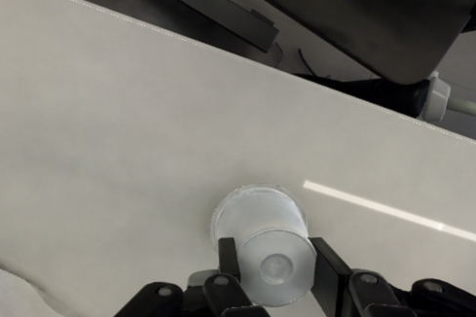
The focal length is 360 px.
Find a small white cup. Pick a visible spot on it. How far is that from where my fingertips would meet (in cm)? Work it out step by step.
Where the fingertips would meet: at (268, 255), depth ≈ 16.7 cm
Small white cup: at (270, 214), depth ≈ 16.2 cm
Forward = object depth - fingertip depth = 16.2 - 16.7 = -0.5 cm
Right of the fingertips ≈ 0.0 cm
Down from the fingertips ≈ -1.9 cm
Straight-line distance = √(forward² + right² + down²) = √((-0.5)² + 0.0² + (-1.9)²) = 2.0 cm
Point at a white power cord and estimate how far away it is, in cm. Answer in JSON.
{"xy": [458, 105], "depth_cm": 23.6}
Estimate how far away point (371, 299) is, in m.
0.108
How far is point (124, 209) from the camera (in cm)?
21.7
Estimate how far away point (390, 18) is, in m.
0.238
